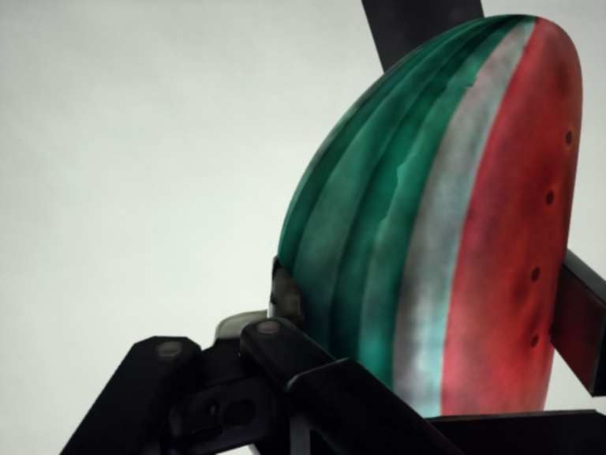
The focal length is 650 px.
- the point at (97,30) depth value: 28.4 centimetres
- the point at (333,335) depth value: 13.9 centimetres
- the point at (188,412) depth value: 11.5 centimetres
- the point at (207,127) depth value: 30.2 centimetres
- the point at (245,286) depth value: 33.2 centimetres
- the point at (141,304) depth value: 33.3 centimetres
